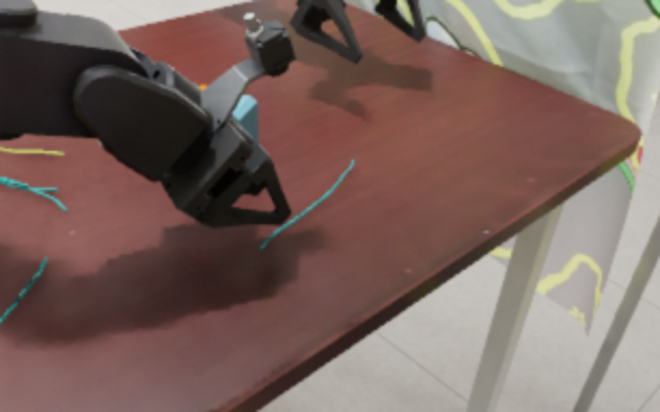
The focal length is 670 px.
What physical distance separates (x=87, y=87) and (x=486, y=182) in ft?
1.332

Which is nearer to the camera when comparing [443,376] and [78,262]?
[78,262]

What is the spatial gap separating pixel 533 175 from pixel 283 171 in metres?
0.254

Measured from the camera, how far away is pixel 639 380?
56.66 inches

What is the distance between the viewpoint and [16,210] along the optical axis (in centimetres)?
58.0

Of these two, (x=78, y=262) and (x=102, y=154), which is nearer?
(x=78, y=262)

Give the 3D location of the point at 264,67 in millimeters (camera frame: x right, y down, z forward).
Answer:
(-45, -95, 470)

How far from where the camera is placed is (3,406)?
1.361 feet

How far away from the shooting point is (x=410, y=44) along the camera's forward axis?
95.3cm

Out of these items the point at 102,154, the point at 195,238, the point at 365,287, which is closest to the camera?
the point at 365,287

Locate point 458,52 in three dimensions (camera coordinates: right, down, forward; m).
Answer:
(0.178, -0.212, 0.938)

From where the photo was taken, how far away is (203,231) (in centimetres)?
57.2

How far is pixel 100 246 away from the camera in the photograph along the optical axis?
54.7 cm

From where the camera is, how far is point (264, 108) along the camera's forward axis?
0.763m

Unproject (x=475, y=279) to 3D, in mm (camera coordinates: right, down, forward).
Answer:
(368, 186, 1685)

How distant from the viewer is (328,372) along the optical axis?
4.616 feet

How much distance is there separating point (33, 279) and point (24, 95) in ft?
0.576

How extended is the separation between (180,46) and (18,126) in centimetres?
52.7

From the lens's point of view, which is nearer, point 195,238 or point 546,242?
point 195,238

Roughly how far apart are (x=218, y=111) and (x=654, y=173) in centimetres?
205.0

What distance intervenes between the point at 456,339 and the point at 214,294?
1092 mm

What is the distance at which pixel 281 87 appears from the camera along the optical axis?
812mm

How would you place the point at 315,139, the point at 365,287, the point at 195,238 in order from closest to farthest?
the point at 365,287
the point at 195,238
the point at 315,139
